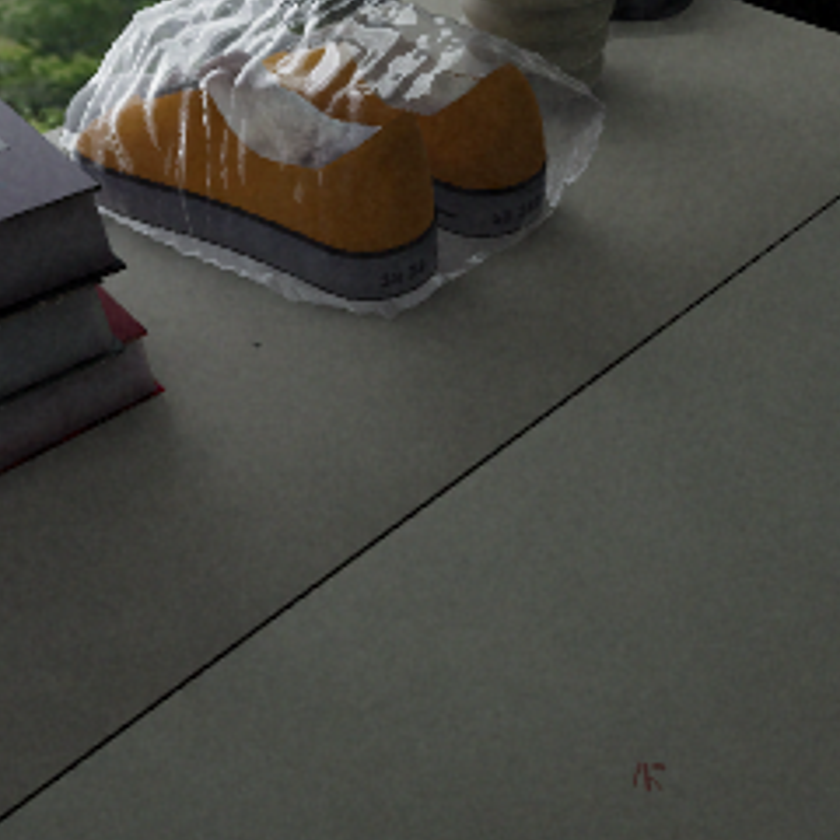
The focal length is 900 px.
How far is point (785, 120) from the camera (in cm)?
59.3
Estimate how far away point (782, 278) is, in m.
0.482
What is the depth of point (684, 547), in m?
0.365
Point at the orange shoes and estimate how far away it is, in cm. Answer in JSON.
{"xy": [432, 152], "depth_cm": 42.6}
